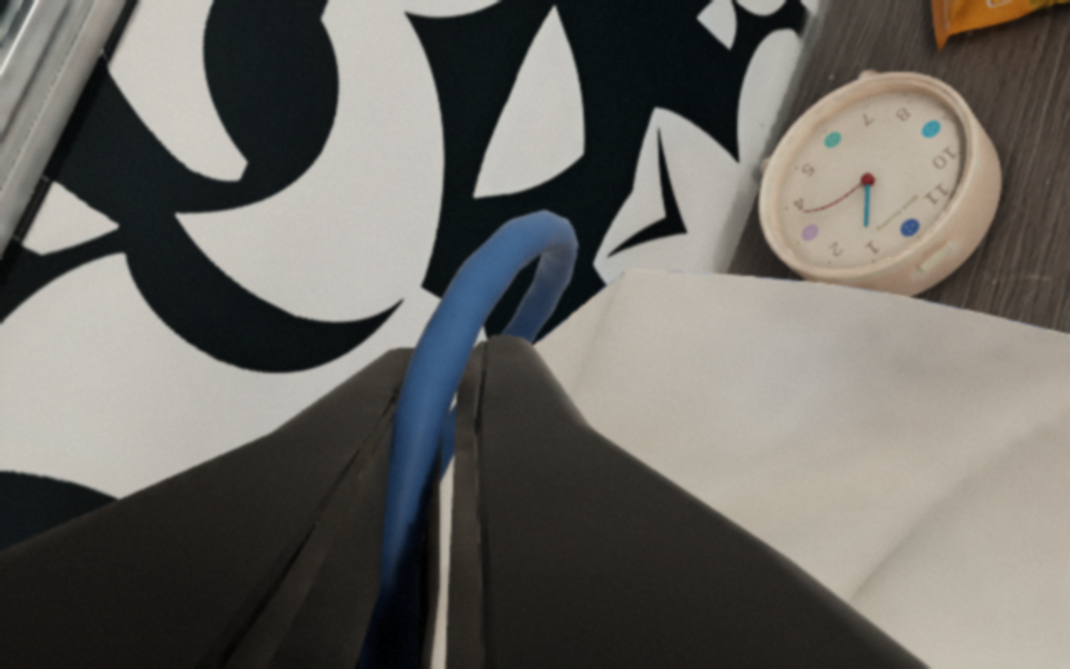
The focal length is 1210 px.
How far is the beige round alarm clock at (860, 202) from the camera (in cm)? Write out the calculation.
Actual size: about 12.1 cm
Opposite edges: (779, 257), (979, 124)
Size in pixels = sqrt((979 - 779)^2 + (257 - 124)^2) = 240 px
Depth = focal length * actual size / size in pixels = 1210 * 12.1 / 240 = 61.0 cm
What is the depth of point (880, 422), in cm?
33.6
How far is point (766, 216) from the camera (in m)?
0.676
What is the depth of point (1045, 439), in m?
0.360
